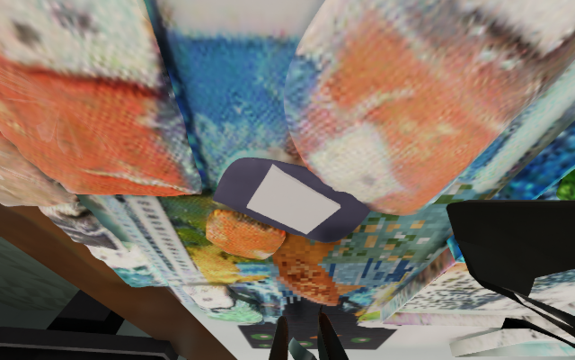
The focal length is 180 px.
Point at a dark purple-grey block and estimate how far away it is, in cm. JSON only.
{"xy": [281, 208], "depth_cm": 6.2}
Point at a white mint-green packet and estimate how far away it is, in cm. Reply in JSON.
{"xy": [216, 310], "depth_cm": 12.3}
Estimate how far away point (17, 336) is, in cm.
18.0
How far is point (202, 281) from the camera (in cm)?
11.1
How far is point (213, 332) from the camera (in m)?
0.177
